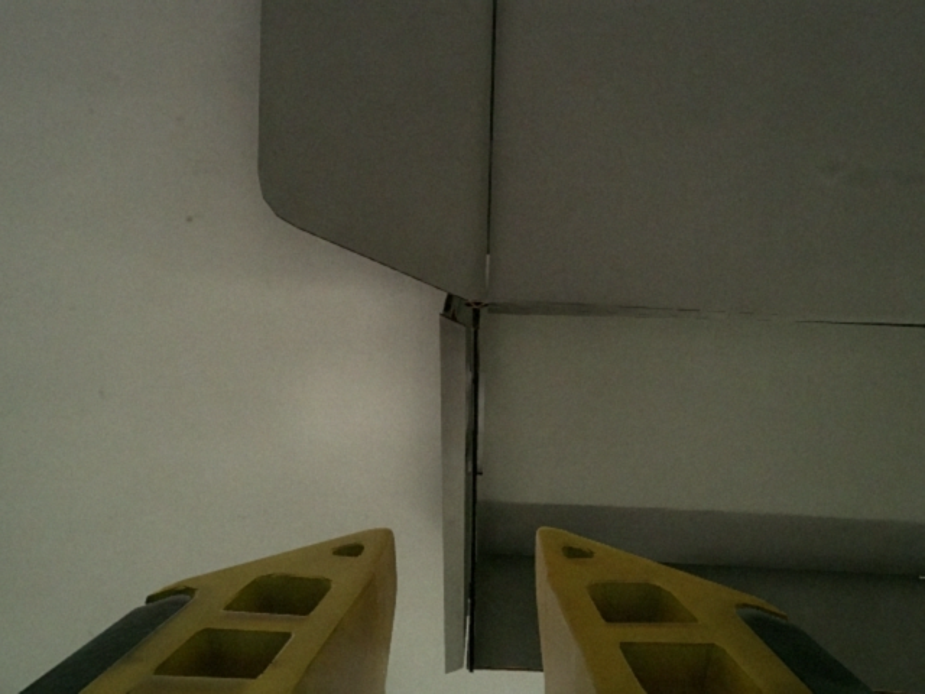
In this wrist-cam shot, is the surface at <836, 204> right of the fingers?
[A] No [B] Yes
[B] Yes
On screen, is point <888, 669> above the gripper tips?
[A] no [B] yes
[A] no
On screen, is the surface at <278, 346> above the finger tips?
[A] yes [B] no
[A] yes
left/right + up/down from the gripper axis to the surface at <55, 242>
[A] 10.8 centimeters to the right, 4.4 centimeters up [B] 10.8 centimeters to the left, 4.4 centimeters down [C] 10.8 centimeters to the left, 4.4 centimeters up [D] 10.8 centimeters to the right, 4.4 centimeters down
[C] 10.8 centimeters to the left, 4.4 centimeters up
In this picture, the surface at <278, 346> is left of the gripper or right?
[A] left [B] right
[A] left
